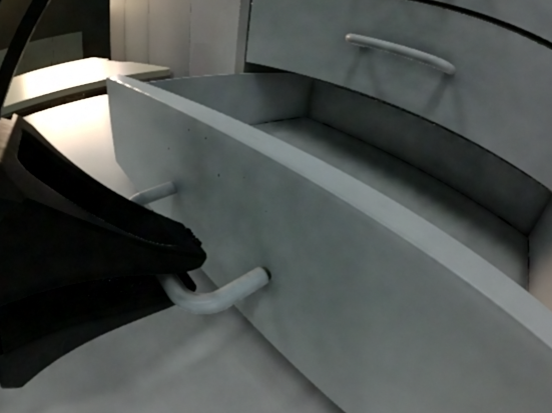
the spot at pixel (x=126, y=241) or the spot at pixel (x=254, y=104) farther away - the spot at pixel (x=254, y=104)
estimated 3D distance, the spot at pixel (x=254, y=104) to the spot at pixel (x=235, y=277) - 0.225 metres
z offset the spot at pixel (x=257, y=43) from the spot at pixel (x=500, y=324) - 0.198 metres
front-most of the spot at pixel (x=211, y=267), the spot at pixel (x=259, y=127) - the spot at pixel (x=211, y=267)
lens-to-spot at pixel (x=235, y=277) distance - 0.107 metres
point-to-point distance the spot at pixel (x=257, y=43)–the spot at pixel (x=126, y=241) - 0.243 metres
